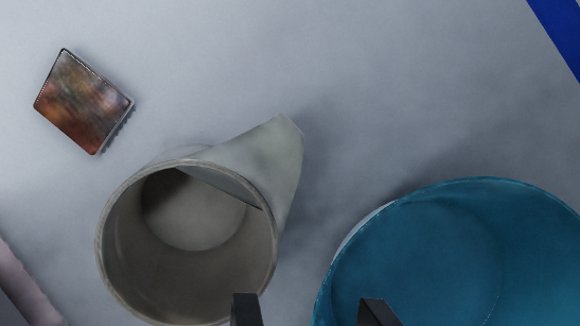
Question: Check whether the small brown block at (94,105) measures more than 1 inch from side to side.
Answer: Yes

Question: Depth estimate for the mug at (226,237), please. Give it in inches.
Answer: 14

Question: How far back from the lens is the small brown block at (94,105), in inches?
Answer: 13

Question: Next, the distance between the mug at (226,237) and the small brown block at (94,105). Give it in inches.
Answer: 4

